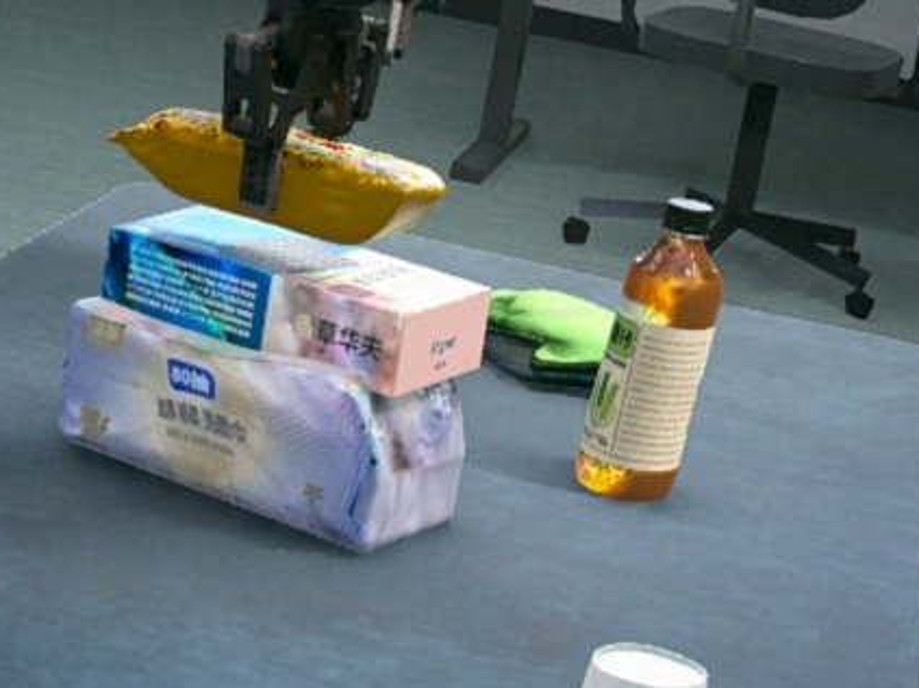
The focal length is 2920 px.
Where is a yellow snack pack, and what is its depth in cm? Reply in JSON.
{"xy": [348, 200], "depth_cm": 162.4}
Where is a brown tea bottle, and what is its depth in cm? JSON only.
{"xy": [668, 363], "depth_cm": 182.5}
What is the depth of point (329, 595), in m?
1.607
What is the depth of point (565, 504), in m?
1.830
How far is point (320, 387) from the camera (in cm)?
165.2
